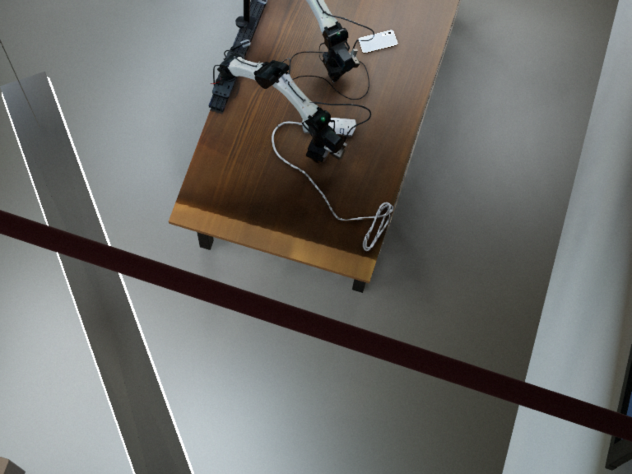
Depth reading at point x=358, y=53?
460 centimeters
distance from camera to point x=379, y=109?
452 centimeters
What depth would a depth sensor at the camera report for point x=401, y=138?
448 centimeters
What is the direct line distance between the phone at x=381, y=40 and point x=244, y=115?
64 centimeters
